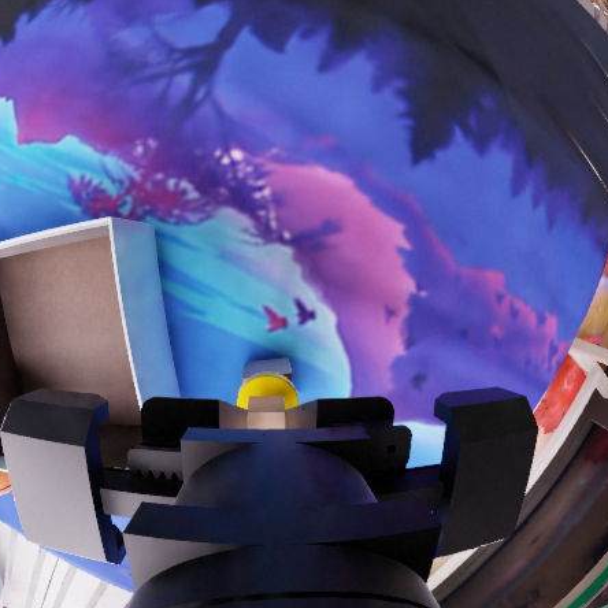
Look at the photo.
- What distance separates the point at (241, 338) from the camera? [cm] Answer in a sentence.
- Its depth is about 23.0 centimeters.
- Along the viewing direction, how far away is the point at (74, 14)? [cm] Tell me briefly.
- Looks like 17.2 centimeters.
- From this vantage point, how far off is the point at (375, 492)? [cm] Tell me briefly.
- Somewhere near 9.8 centimeters.
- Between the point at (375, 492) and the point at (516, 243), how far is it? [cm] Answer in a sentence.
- My estimate is 23.1 centimeters.
